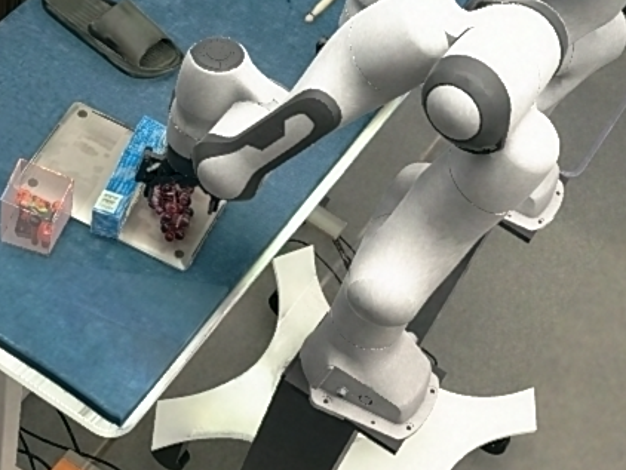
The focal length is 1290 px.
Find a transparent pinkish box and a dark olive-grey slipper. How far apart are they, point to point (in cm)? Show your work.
Transparent pinkish box: at (27, 192), depth ≈ 188.1 cm
Dark olive-grey slipper: at (131, 49), depth ≈ 217.1 cm
Offset across the image ≈ 28.6 cm
Depth offset = 217.1 − 188.1 = 29.0 cm
Distance = √(offset across the image² + depth offset²) = √(28.6² + 29.0²) = 40.7 cm
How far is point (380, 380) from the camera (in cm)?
189.9
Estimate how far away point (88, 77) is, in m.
2.167
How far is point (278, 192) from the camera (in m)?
2.146
